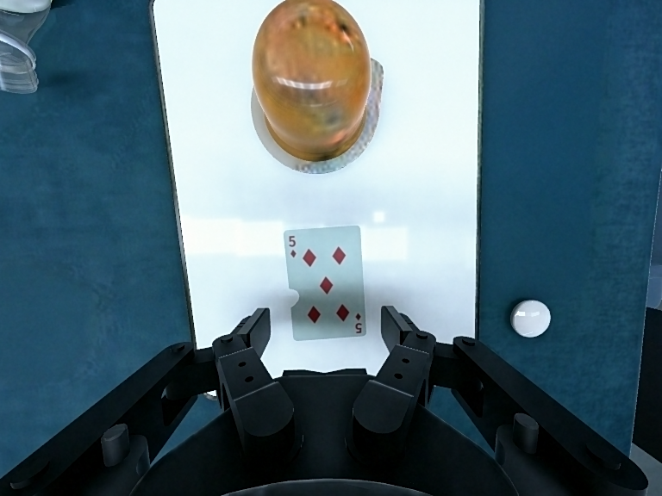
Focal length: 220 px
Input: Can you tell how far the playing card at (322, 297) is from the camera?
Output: About 6.6 in from the camera.
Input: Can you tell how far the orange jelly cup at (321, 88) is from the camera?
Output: About 4.0 in from the camera.
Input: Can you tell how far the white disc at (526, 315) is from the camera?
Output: About 6.6 in from the camera.
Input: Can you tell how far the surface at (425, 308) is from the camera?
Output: About 6.7 in from the camera.
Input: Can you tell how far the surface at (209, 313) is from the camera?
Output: About 6.6 in from the camera.
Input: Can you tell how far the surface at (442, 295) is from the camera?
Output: About 6.7 in from the camera.
